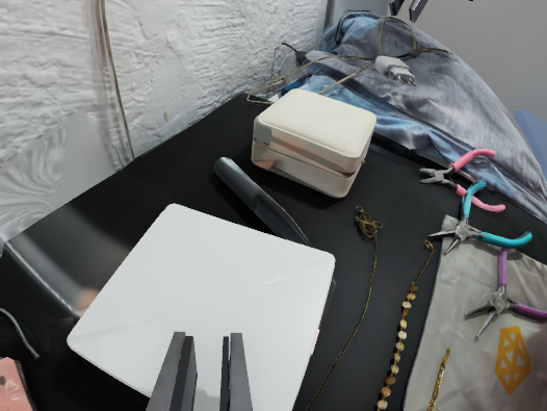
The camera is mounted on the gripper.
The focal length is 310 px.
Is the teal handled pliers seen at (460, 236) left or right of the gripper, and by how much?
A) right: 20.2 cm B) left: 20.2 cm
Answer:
A
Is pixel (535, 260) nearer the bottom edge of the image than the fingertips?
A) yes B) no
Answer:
B
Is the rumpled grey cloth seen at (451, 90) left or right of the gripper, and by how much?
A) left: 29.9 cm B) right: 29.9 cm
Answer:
B
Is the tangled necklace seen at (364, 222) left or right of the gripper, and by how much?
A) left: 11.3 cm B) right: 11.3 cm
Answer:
B
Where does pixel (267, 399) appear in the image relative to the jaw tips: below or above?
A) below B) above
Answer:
A
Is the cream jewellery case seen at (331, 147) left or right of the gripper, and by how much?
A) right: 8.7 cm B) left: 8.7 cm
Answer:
A
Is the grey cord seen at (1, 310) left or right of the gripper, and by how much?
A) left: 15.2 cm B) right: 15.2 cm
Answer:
A
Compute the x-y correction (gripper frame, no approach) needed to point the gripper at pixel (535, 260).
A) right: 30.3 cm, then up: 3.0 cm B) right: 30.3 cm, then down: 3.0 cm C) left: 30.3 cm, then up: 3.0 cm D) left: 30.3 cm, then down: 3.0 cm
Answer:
B
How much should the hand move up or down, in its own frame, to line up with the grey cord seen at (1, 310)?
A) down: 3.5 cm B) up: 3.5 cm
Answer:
A
